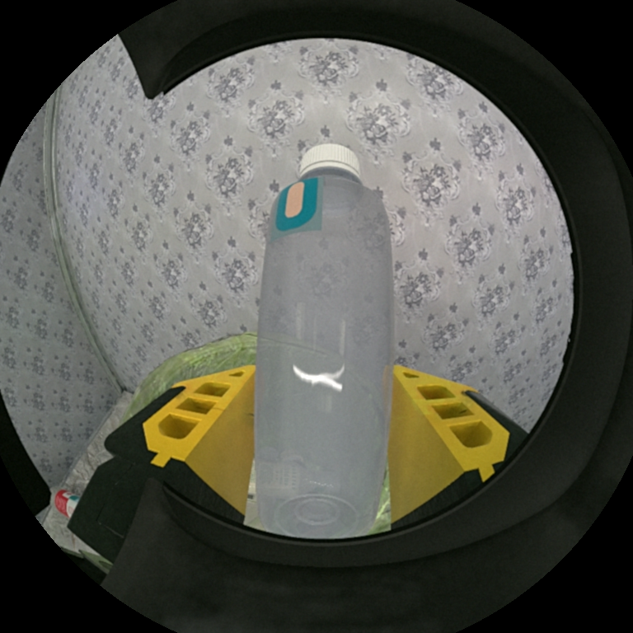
<question>Let me know the depth of the spot at pixel 233,238. Tell me briefly.</question>
<answer>Depth: 11 inches.</answer>
<question>Tell me by how much the spot at pixel 561,290 is farther from the camera than the plastic bottle seen at 343,405. Tell me briefly.</question>
<answer>6 inches.</answer>
<question>camera distance: the spot at pixel 112,245 less than the spot at pixel 179,125? (Y/N)</question>
<answer>N.</answer>
<question>Estimate the camera's range to the spot at pixel 208,166. Tell me briefly.</question>
<answer>Close to 9 inches.</answer>
<question>If I'm looking through this camera, how far away is the spot at pixel 261,168? Tell me briefly.</question>
<answer>About 9 inches from the camera.</answer>
<question>How much distance separates the camera from the spot at pixel 529,373? Tell me briefly.</question>
<answer>It's about 12 inches away.</answer>
<question>What's the spatial distance between the plastic bottle seen at 343,405 and the spot at pixel 261,168? Tell me briefly.</question>
<answer>Looks like 10 inches.</answer>
